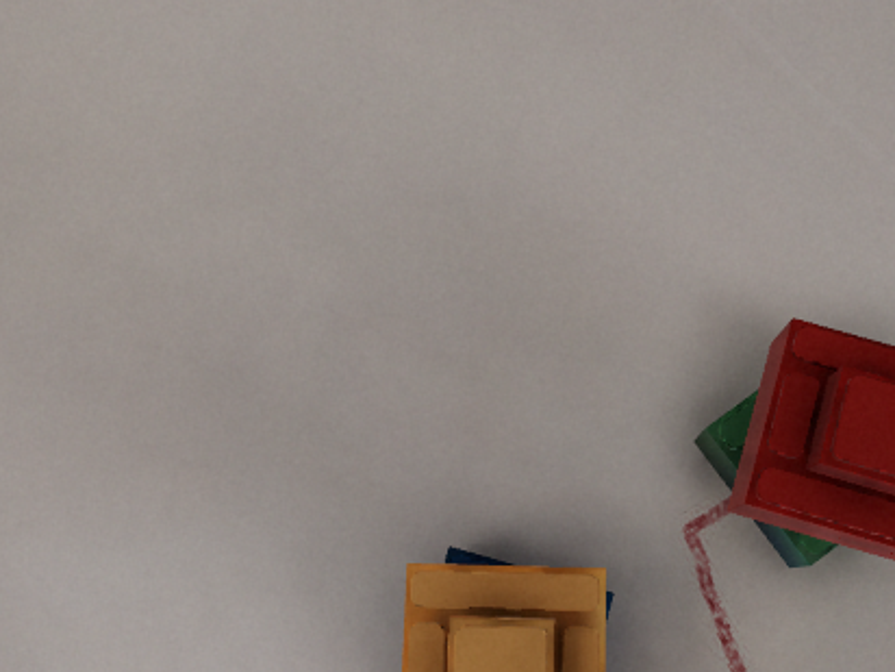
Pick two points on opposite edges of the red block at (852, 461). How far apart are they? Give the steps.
Physical size ≈ 3.4 cm
Edge pixels: (830, 541), (885, 343)
Size in the image = √((885 - 830)² + (541 - 343)²) = 205 px
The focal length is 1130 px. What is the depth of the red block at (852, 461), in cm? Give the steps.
Depth = focal length · physical size / size in the image = 1130 · 3.4 / 205 = 18.7 cm
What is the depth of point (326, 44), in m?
0.251
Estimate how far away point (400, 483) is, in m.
0.233
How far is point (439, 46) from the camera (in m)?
0.251
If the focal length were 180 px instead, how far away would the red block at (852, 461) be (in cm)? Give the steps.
Depth = focal length · physical size / size in the image = 180 · 3.4 / 205 = 3.0 cm
